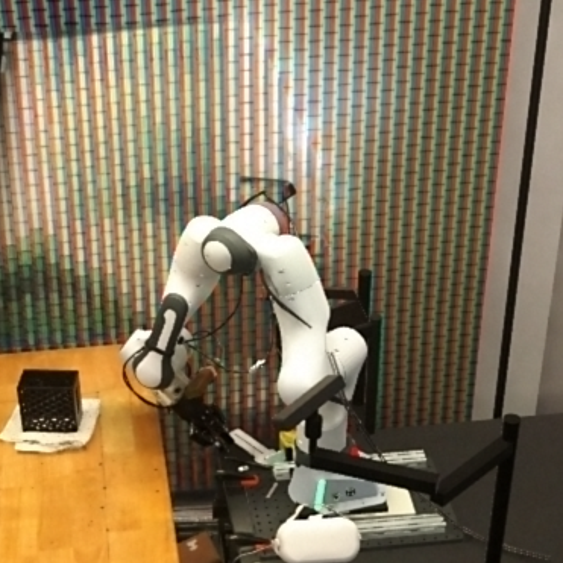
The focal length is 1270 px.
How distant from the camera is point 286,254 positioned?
2.60 meters

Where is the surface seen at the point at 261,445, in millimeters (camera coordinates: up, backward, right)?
(-401, -3087, -48)

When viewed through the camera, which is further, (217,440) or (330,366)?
(217,440)

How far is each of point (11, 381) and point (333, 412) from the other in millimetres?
932

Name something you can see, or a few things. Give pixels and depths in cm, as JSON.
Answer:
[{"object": "headset", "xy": [327, 547], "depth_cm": 251.5}, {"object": "black open-top container", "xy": [37, 384], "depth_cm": 301.3}, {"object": "white cloth", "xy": [87, 428], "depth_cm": 301.0}]

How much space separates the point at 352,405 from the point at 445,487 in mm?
947

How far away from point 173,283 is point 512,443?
2.634ft

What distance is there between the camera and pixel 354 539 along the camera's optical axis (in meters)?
2.53

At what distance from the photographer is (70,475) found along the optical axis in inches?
113.21

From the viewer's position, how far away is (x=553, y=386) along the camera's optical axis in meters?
4.28

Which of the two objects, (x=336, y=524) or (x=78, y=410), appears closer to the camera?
(x=336, y=524)

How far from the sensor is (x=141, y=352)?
2.82 meters

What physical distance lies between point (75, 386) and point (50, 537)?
0.41 m

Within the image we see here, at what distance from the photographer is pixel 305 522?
2527 millimetres

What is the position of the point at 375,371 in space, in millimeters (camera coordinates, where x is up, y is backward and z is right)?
(-215, -3046, 226)

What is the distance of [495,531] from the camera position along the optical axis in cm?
259.3

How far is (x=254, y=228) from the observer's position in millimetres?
2627

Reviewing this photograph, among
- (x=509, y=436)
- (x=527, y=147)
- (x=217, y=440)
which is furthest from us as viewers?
(x=527, y=147)
